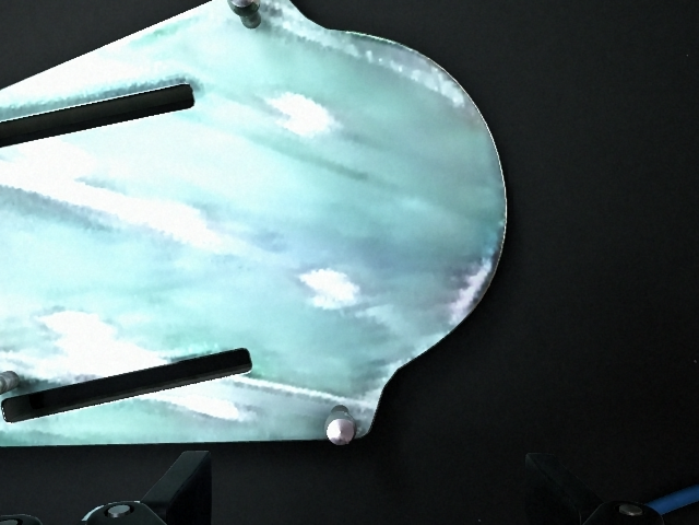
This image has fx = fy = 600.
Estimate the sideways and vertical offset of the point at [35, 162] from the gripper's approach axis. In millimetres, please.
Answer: left: 130 millimetres; up: 99 millimetres
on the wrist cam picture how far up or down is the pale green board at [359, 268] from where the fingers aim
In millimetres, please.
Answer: up: 57 millimetres
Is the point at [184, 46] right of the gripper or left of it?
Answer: left
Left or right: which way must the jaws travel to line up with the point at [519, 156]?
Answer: right
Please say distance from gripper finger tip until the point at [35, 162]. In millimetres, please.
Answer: 177 millimetres
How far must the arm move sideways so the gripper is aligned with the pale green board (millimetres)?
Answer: left: 1 millimetre
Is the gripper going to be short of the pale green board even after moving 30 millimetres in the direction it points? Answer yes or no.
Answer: yes
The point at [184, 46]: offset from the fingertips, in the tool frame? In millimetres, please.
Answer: left: 71 millimetres; up: 145 millimetres; forward: 70 millimetres
